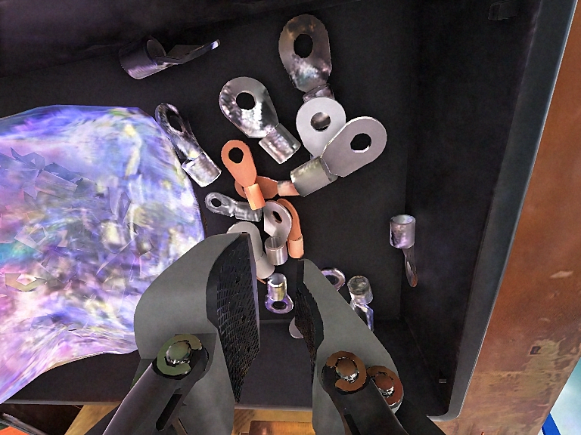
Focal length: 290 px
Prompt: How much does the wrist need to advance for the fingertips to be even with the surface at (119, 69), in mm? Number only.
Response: 69

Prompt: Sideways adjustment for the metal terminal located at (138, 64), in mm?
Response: left: 59

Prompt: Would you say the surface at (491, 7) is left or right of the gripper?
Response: right

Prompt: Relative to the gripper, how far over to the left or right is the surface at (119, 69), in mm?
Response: left: 77

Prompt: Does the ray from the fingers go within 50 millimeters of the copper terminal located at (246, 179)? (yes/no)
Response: Yes

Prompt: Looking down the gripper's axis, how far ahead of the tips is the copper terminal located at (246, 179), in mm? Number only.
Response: 52

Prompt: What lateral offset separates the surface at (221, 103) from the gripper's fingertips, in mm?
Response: left: 25

